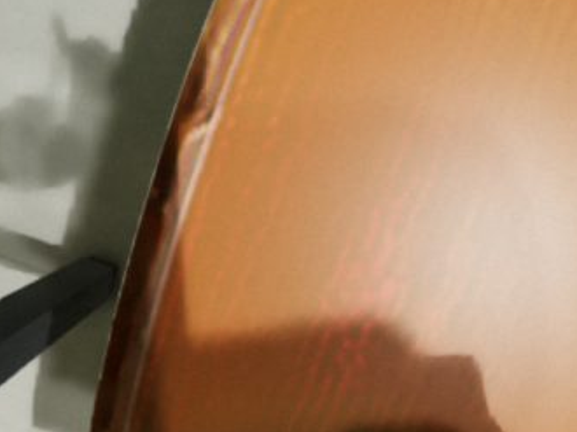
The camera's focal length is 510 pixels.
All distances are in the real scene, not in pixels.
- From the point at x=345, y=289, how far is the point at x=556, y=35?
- 0.06 meters
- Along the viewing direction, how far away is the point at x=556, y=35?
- 0.08 meters
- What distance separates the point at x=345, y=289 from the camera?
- 0.09 meters
